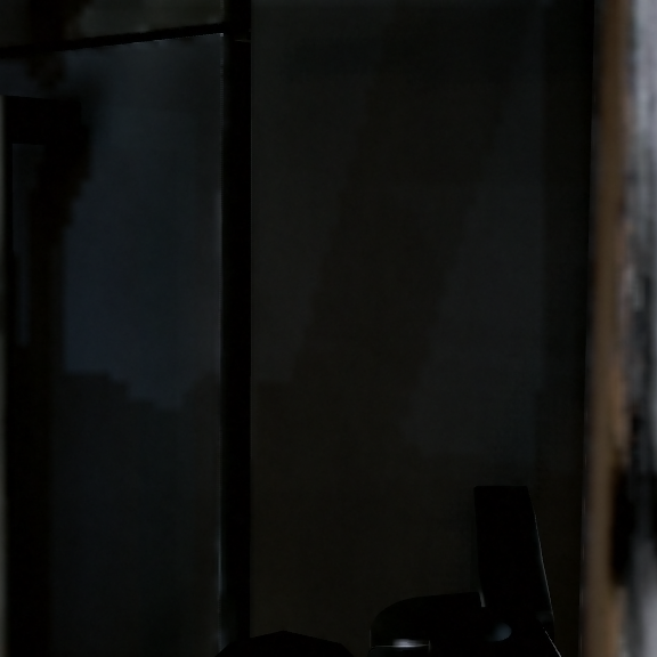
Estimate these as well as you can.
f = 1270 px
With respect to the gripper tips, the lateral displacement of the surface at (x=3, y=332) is twelve centimetres left.
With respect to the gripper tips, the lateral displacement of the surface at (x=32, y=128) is eleven centimetres left.
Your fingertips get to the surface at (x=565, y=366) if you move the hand one centimetre left, one centimetre up and six centimetres forward.
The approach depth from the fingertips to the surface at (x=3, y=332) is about eleven centimetres.
